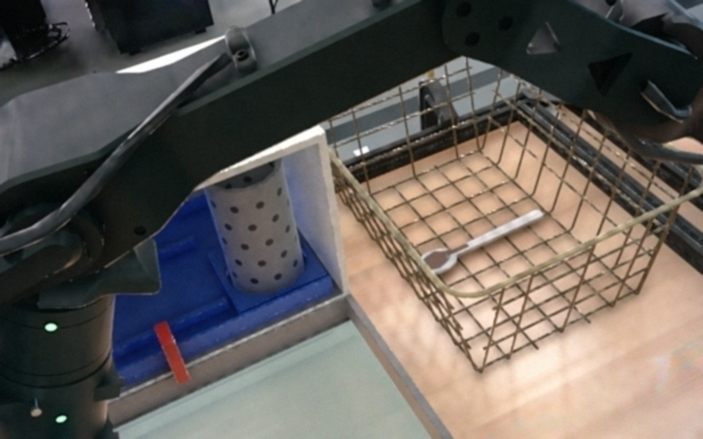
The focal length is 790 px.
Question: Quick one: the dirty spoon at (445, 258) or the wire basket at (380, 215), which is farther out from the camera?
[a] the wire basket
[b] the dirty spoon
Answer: b

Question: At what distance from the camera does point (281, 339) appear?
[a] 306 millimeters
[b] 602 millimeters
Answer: b

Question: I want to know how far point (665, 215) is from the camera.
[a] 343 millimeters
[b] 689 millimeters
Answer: b

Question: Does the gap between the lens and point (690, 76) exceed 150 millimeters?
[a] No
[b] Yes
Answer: b

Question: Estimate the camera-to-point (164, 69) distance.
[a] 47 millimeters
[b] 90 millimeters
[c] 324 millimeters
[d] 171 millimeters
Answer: c

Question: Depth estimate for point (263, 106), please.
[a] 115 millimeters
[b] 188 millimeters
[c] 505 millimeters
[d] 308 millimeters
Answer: d

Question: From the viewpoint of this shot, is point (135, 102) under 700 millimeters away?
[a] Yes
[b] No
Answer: a

